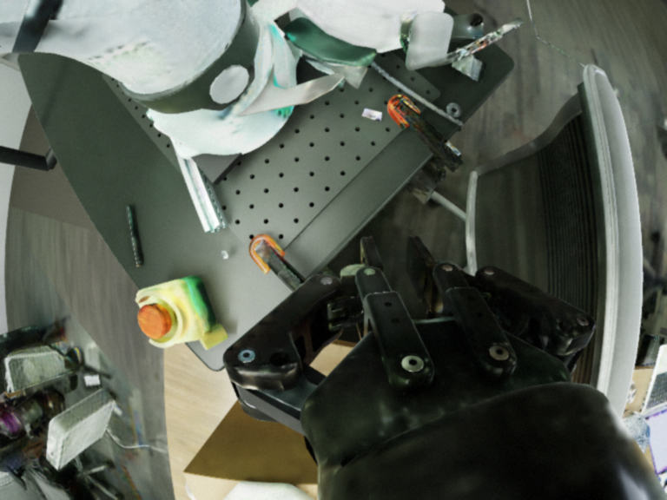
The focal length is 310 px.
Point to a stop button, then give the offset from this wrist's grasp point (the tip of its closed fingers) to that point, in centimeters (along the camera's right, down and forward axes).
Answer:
(175, 322), offset (-21.4, 8.2, 14.1)

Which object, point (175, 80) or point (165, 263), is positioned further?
point (165, 263)

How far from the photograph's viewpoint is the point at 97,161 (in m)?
0.379

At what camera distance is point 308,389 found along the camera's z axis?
0.265ft

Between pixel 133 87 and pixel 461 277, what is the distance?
0.776 feet

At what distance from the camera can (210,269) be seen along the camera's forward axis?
369mm

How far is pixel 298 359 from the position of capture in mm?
83

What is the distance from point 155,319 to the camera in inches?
11.17

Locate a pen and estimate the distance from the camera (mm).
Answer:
(138, 259), 368 mm

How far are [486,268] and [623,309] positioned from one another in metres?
0.205

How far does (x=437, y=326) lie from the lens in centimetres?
9.5

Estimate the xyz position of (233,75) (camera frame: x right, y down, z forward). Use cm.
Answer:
(-7.5, -12.9, 19.3)

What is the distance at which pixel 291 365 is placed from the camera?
0.080 m

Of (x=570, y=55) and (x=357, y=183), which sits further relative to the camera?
(x=570, y=55)

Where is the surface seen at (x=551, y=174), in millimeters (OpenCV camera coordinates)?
(397, -139, 447)

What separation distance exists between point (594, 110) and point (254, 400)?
322 millimetres

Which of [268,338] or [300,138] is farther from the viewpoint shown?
[300,138]

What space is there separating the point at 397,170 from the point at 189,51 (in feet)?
0.859

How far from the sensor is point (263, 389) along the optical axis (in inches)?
3.17
